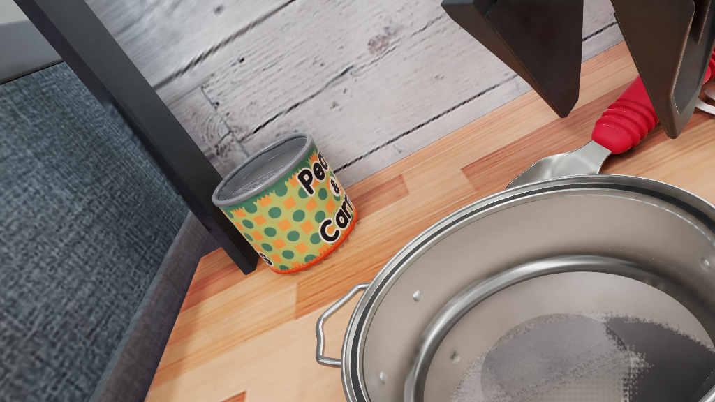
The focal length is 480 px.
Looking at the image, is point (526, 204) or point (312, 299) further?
point (312, 299)

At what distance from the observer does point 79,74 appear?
0.812 ft

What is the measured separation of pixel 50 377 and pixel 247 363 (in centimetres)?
8.9

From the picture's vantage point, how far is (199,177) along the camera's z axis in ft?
0.98

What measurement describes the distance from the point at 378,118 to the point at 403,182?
4.8 cm

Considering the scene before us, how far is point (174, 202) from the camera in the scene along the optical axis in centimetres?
39.9

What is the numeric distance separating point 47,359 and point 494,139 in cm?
26.0

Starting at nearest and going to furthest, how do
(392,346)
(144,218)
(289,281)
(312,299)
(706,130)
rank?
(392,346), (706,130), (312,299), (289,281), (144,218)

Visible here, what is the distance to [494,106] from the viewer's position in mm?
315

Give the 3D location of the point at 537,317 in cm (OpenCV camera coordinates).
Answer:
(5.8, 3.7, 15.3)

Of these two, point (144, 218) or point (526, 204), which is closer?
point (526, 204)

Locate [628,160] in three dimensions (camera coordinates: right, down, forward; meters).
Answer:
(0.118, -0.018, 0.206)

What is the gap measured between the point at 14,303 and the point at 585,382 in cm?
24.0

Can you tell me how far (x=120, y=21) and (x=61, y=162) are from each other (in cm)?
9.5

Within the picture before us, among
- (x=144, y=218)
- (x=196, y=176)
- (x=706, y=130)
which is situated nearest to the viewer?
(x=706, y=130)

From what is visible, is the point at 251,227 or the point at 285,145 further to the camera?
the point at 285,145

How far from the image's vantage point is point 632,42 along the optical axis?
0.15m

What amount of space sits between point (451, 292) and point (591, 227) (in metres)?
0.05

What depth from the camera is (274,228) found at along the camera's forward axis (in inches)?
10.21

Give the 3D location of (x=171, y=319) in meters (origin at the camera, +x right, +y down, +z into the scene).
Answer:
(-0.121, 0.077, 0.309)

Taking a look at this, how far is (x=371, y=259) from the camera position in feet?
0.81

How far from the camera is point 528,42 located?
0.664 feet

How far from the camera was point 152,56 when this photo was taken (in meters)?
0.29
